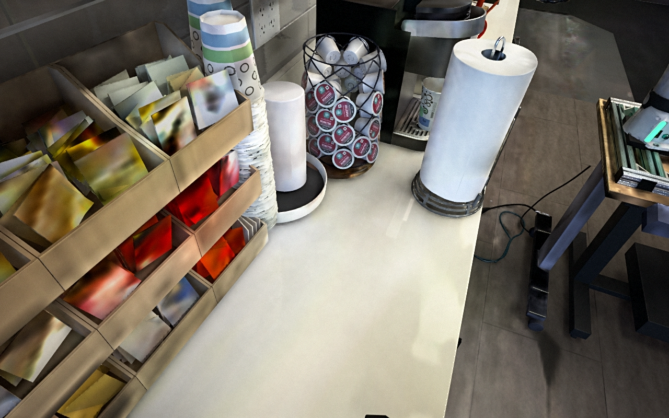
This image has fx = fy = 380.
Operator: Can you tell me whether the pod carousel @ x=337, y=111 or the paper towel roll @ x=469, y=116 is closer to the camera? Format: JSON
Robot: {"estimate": "paper towel roll"}
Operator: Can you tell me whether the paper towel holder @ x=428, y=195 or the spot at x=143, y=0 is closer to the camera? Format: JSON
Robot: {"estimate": "spot at x=143, y=0"}
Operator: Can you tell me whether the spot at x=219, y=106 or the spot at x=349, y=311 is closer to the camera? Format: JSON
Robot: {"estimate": "spot at x=219, y=106"}
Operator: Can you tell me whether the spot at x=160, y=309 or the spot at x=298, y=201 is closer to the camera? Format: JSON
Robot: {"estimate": "spot at x=160, y=309"}
